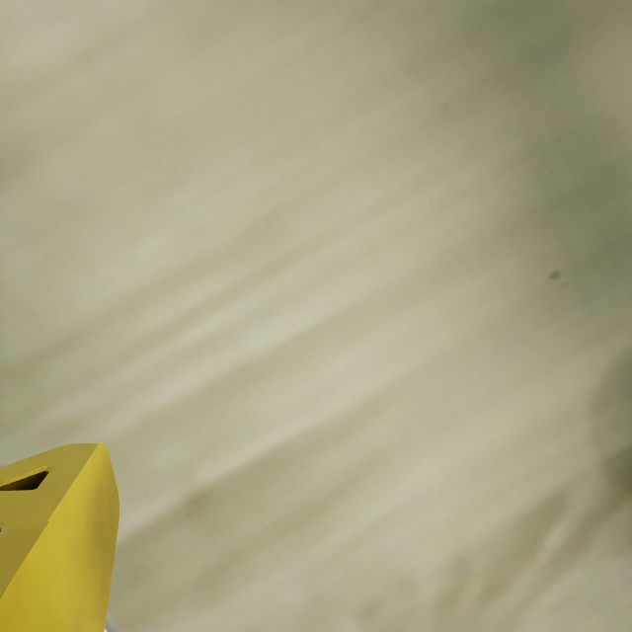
1. Should the hand be moved left or right to match up with the surface at (390, 291)? Return JSON.
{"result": "right"}
2. Can you tell me the distance from the gripper's fingers to the surface at (65, 131), in cm? Return JSON.
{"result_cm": 27.2}
3. Euclidean distance, fingertips → the surface at (226, 605), in cm? Return JSON.
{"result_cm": 28.3}
